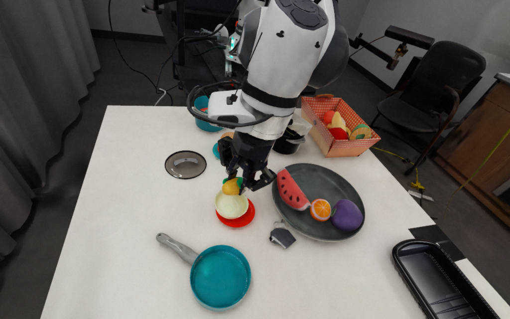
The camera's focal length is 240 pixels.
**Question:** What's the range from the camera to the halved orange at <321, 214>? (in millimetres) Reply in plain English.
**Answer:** That's 571 millimeters.

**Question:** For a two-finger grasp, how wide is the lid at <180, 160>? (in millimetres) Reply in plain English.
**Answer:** It measures about 113 millimeters.

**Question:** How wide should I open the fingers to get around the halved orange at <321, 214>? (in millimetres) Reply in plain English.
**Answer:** Approximately 53 millimeters.

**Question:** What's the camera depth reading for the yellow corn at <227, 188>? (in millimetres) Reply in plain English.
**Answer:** Around 476 millimeters.

